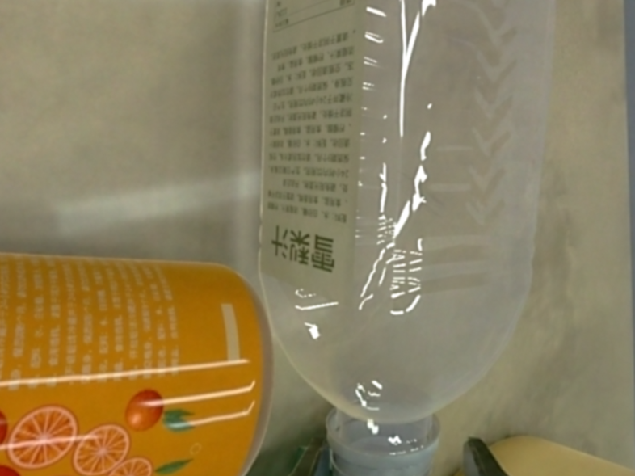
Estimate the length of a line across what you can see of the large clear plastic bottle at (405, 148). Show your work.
Real size ≈ 9.5 cm
Edges: (262, 143), (543, 154)
Size in the image = √((543 - 262)² + (154 - 143)²) = 281 px
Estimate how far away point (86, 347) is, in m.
0.099
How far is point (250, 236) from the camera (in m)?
0.188
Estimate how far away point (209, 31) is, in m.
0.173
